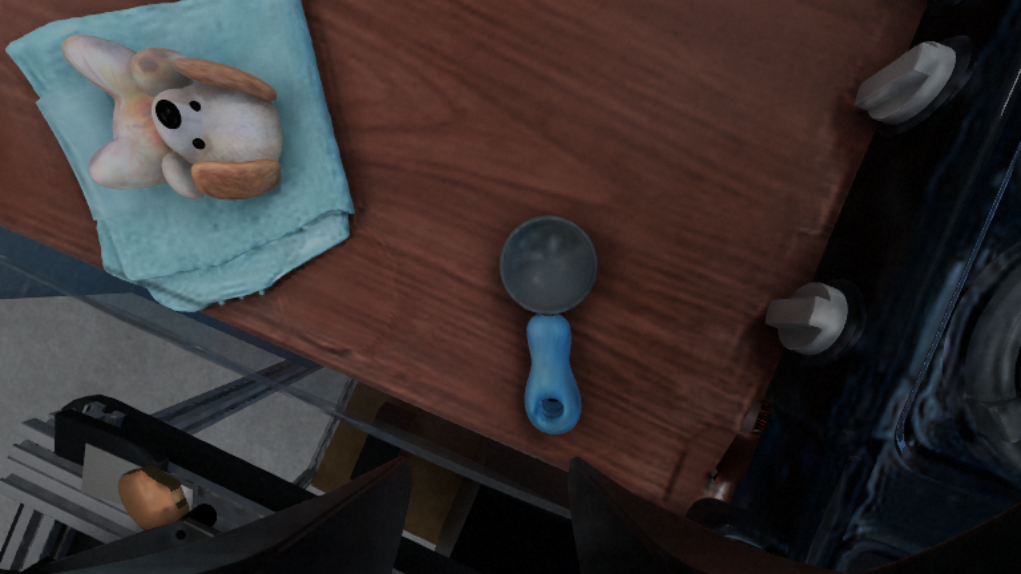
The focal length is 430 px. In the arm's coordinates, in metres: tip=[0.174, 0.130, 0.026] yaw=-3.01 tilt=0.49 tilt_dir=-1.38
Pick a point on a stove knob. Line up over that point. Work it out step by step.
Stove knob: pixel (804, 314)
Where the gripper would land: (501, 397)
Gap right in the picture ≈ 0.109 m
Gap up in the picture ≈ 0.040 m
Picture right, in the arm's axes = (cos(yaw), sin(yaw)) = (cos(-3.01), sin(-3.01)) = (-0.991, -0.131)
Picture up, in the arm's axes = (-sin(yaw), cos(yaw)) = (0.131, -0.991)
Move = gap right · picture right + gap up · picture up = 0.109 · (-0.991, -0.131) + 0.040 · (0.131, -0.991) = (-0.103, -0.054) m
Goal = tip + move = (0.174, 0.130) + (-0.103, -0.054) = (0.071, 0.076) m
Distance to move = √((-0.103)² + (-0.054)²) = 0.116 m
Lined up before the move (within 0.02 m)? 0.116 ≥ 0.02, so no
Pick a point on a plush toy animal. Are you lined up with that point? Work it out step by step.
Plush toy animal: pixel (153, 106)
Where the gripper would land: (501, 397)
Gap right in the picture ≈ -0.115 m
Gap up in the picture ≈ 0.110 m
Picture right, in the arm's axes = (cos(yaw), sin(yaw)) = (cos(-3.01), sin(-3.01)) = (-0.991, -0.131)
Picture up, in the arm's axes = (-sin(yaw), cos(yaw)) = (0.131, -0.991)
Move = gap right · picture right + gap up · picture up = -0.115 · (-0.991, -0.131) + 0.110 · (0.131, -0.991) = (0.128, -0.094) m
Goal = tip + move = (0.174, 0.130) + (0.128, -0.094) = (0.302, 0.036) m
Distance to move = √(0.128² + (-0.094)²) = 0.159 m
Lined up (within 0.02 m)? 0.159 ≥ 0.02, so no
